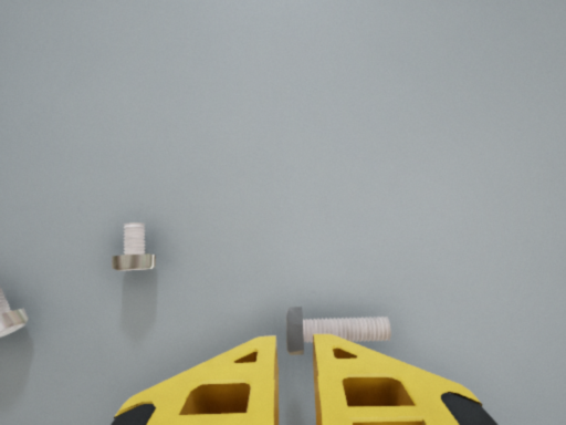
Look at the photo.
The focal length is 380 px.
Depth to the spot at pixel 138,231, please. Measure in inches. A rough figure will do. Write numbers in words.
four inches

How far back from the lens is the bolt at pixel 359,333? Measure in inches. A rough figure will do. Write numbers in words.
four inches

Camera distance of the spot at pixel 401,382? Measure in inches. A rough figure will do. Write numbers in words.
three inches

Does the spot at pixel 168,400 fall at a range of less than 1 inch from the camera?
no

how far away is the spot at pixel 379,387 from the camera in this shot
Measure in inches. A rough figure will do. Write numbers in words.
three inches

